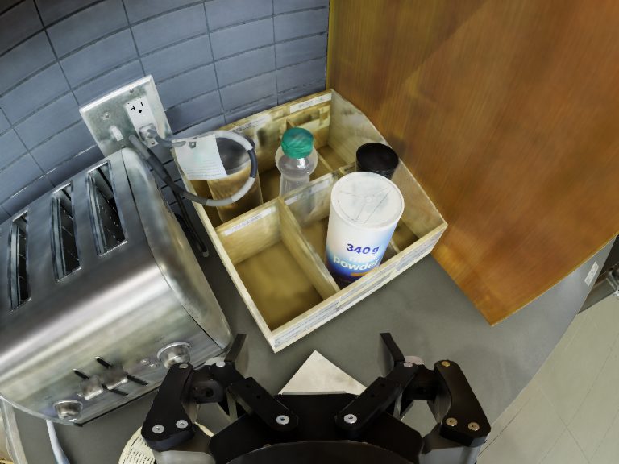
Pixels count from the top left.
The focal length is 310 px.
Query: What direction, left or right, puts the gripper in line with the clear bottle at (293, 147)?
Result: left
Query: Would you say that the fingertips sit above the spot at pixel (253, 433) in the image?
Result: yes
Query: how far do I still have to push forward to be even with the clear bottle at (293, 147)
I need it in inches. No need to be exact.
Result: 7 inches
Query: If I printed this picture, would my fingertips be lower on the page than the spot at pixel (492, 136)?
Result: yes
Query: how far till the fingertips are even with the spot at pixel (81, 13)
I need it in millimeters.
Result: 71 millimeters
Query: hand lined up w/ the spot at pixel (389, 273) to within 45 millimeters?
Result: no
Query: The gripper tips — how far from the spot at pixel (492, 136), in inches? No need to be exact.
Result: 11 inches
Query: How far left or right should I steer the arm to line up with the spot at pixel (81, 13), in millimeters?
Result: left by 265 millimeters
